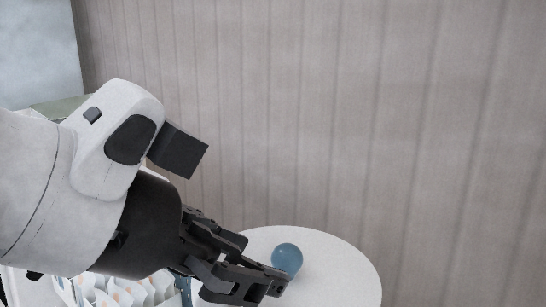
What is the distance between the camera and the spot at (543, 85)? 17.9 inches
Tell me how far into the scene the spot at (3, 155) sits, measured from the camera. 8.7 inches
Looking at this photo, what's the depth of the spot at (60, 234)? 9.4 inches
Estimate the camera's range to the spot at (470, 148). 20.7 inches
What's the distance from my viewpoint to the spot at (424, 186)? 23.0 inches
How far away from the viewer does the spot at (486, 48) sit? 19.0 inches
how far the spot at (3, 155) from the spot at (470, 148) 19.0 inches
Tell me the distance between the camera and the spot at (210, 79). 33.9 inches
